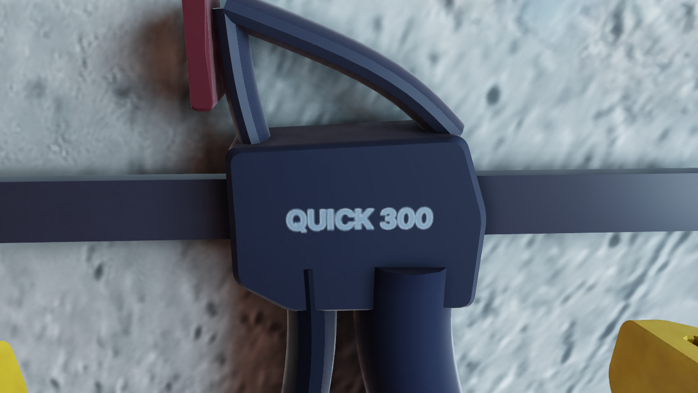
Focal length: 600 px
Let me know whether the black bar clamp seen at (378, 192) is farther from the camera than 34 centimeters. Nope.
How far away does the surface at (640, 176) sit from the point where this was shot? 18.1 centimeters.
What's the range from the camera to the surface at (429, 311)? 17.7 centimeters.
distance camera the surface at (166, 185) 17.5 centimeters.
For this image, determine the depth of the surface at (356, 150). 16.3 centimeters.
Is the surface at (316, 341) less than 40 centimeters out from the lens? Yep.
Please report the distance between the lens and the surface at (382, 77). 16.1 centimeters.
